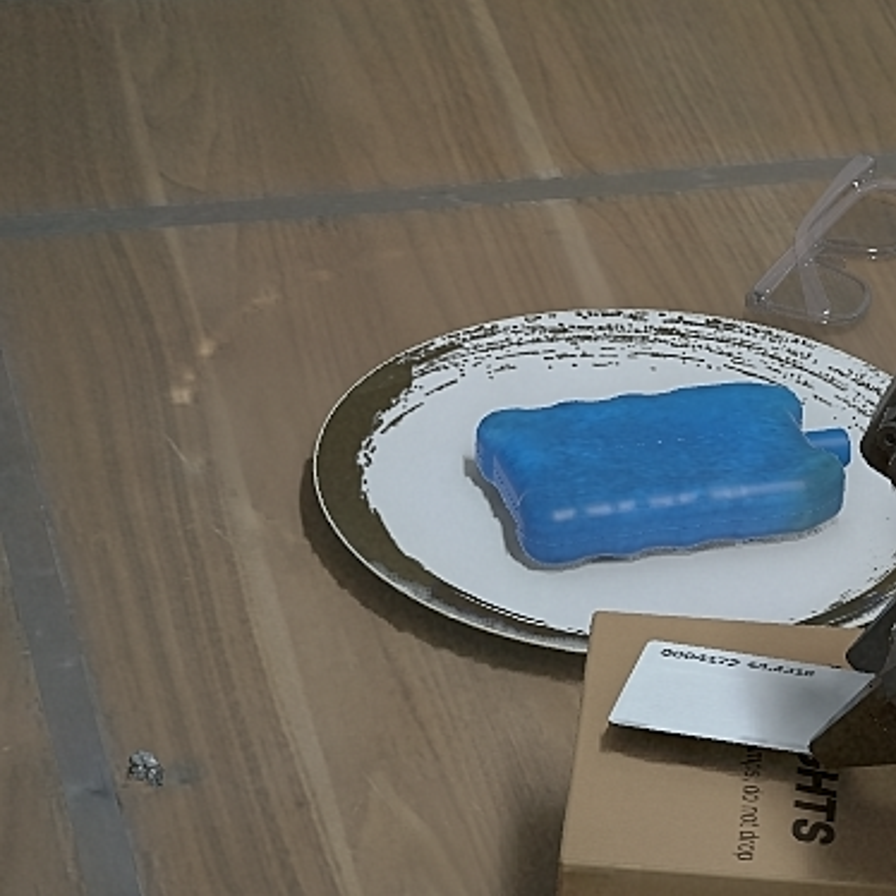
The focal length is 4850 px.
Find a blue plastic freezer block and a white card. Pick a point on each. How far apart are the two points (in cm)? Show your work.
Blue plastic freezer block: pixel (564, 451), depth ≈ 188.9 cm
White card: pixel (751, 717), depth ≈ 160.7 cm
Offset in the image plane ≈ 10.9 cm
Depth offset = 188.9 − 160.7 = 28.2 cm
Distance = √(offset in the image plane² + depth offset²) = √(10.9² + 28.2²) = 30.2 cm
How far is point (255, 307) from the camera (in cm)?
203.5
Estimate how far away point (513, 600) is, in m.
1.840
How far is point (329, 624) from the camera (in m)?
1.828
